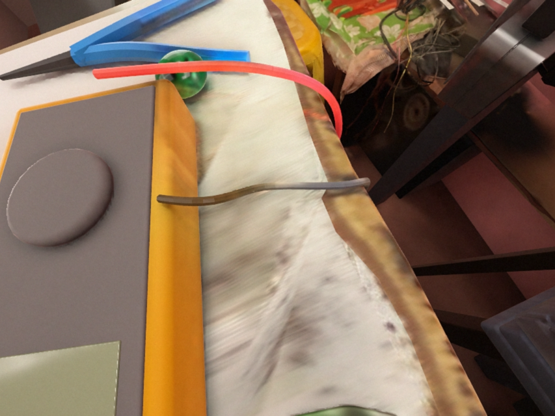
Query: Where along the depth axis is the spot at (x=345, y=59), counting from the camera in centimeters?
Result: 72.9 cm
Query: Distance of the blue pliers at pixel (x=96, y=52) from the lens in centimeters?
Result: 12.2 cm
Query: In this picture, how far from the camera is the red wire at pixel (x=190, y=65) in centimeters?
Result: 8.1 cm
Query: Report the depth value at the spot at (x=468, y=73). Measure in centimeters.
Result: 11.4 cm
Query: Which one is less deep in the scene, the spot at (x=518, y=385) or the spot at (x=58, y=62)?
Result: The spot at (x=58, y=62)
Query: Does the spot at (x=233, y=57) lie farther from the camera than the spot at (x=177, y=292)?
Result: Yep
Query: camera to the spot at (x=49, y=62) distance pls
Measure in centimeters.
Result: 12.3 cm
